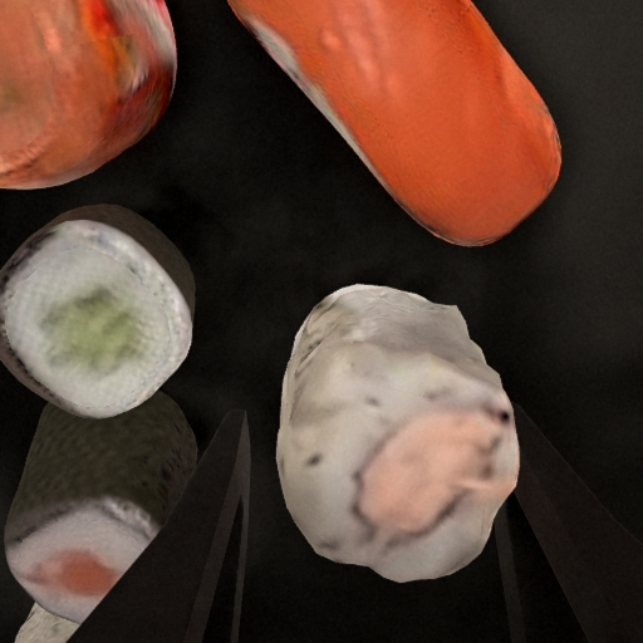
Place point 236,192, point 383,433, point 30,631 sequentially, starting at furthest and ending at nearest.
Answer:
point 30,631
point 236,192
point 383,433

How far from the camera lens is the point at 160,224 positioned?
0.431 feet

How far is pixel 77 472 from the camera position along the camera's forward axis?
125 millimetres

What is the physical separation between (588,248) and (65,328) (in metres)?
0.10

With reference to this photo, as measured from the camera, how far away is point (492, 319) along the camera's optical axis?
140 mm

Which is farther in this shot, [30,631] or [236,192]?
[30,631]

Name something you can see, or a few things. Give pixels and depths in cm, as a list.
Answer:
- sushi roll (374,364): 10.2 cm
- salmon nigiri (501,145): 10.1 cm
- cucumber maki (124,338): 10.3 cm

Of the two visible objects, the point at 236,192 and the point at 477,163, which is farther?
the point at 236,192

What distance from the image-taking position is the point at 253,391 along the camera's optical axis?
14.9cm

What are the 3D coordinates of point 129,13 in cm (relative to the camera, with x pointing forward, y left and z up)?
(9.8, 2.7, 4.4)

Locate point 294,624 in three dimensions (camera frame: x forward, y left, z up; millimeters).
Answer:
(183, 7, -80)

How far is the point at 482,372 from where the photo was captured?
0.11 metres

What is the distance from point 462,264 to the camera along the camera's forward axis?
134 millimetres

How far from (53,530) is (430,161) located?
0.291 feet

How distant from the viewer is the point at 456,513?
0.371 feet

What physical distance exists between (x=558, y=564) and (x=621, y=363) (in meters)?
0.06

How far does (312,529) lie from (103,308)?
5.0 centimetres

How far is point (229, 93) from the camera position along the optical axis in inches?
4.73
